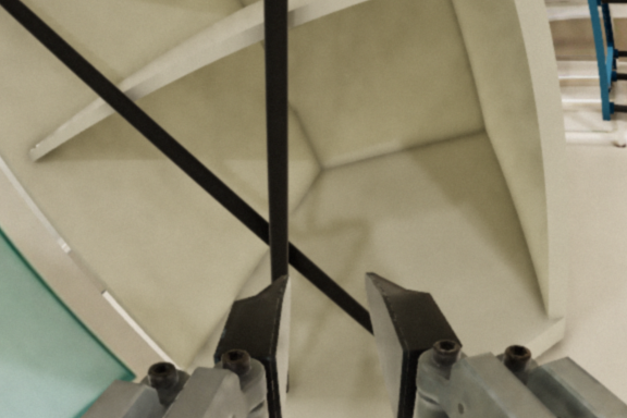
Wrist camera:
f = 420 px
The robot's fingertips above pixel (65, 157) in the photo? No.
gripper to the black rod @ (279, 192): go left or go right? Left.
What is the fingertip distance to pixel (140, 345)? Roughly 28.1 cm.
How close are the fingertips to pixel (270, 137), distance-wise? Roughly 8.6 cm.
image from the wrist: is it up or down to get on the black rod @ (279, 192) Up.
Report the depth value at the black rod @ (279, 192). Roughly 21.1 cm.
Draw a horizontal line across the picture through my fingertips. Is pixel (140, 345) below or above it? Below.
